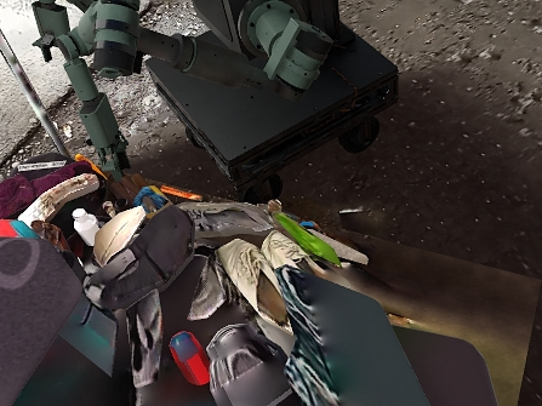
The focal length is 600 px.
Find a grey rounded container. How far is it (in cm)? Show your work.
Location: (249, 369)
Endpoints: (209, 386), (284, 351)
Span in the image = √((284 - 209)² + (386 - 351)²) = 83 px
Physical span ≈ 13.6 cm
Distance = focal length × physical span / span in the image = 600 × 13.6 / 83 = 98.3 cm
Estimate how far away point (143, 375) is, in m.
1.040
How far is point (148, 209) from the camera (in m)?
1.378
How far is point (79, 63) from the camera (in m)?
1.301
